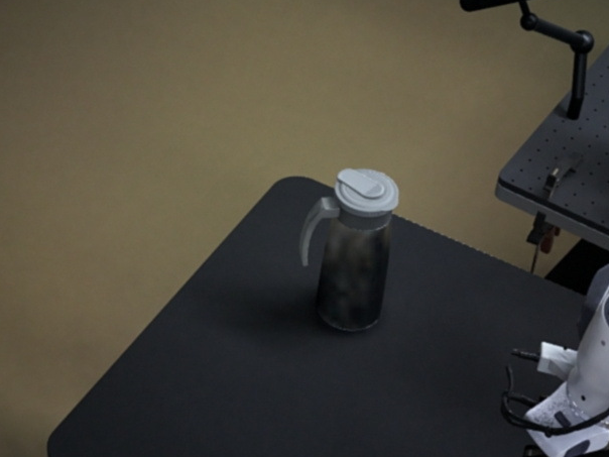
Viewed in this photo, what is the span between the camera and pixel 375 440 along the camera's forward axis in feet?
6.82

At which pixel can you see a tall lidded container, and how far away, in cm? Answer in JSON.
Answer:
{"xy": [351, 301], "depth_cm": 217.4}

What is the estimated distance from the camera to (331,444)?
6.786 ft

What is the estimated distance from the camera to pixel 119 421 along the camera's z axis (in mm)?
2065

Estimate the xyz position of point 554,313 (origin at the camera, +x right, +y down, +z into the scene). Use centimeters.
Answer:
(36.7, 12.4, 228.5)

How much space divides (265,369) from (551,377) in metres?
0.40

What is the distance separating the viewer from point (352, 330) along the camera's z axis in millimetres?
2213

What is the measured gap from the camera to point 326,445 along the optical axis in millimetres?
2066

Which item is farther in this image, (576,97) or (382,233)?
(576,97)

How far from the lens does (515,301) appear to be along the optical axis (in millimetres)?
2296

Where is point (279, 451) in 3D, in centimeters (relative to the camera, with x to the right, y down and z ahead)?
(-3.3, 29.5, 205.2)

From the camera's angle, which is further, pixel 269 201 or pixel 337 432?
pixel 269 201

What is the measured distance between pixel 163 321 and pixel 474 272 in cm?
47.8

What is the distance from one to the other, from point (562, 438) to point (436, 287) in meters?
0.66

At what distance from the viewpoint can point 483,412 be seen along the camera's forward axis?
2.13 m

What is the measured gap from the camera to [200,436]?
205.8 cm

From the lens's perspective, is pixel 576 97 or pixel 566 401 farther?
pixel 576 97

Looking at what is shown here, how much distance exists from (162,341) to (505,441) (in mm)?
494
